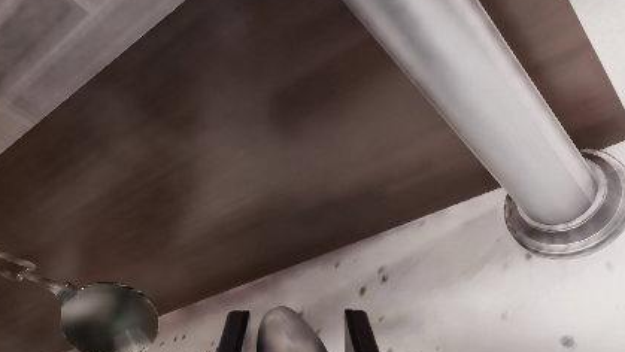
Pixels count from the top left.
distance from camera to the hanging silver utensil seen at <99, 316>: 0.220 m
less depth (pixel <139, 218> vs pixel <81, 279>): pixel <139, 218>
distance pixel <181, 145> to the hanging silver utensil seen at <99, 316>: 0.077 m
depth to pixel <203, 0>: 0.169 m
